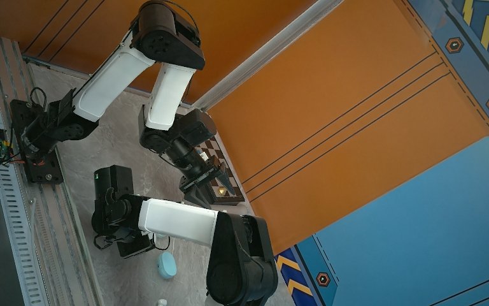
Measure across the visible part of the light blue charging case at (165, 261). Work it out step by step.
Real size ≈ 5.9 cm
Opposite edges: (163, 252), (169, 277)
Apparent size = √((169 − 163)² + (277 − 252)²) = 26 px
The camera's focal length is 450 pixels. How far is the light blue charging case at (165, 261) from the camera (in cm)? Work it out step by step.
Depth = focal length × real size ÷ apparent size = 450 × 5.9 ÷ 26 = 102.1 cm
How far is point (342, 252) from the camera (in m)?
1.383
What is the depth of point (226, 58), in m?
1.536
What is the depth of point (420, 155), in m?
1.289
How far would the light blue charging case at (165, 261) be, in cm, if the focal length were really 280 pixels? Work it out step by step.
Depth = focal length × real size ÷ apparent size = 280 × 5.9 ÷ 26 = 63.5 cm
